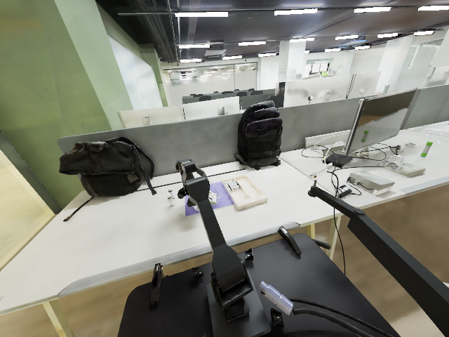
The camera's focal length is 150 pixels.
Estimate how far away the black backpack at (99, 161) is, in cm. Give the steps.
True size ≈ 36.6 cm
Edges: (93, 141), (110, 197)
Apparent size = √((110 − 93)² + (197 − 141)²) = 59 px
Distance = focal length × true size / apparent size = 150 × 36.6 / 59 = 93.1 cm
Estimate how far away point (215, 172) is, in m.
1.214
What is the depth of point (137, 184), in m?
1.099
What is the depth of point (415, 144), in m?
1.305
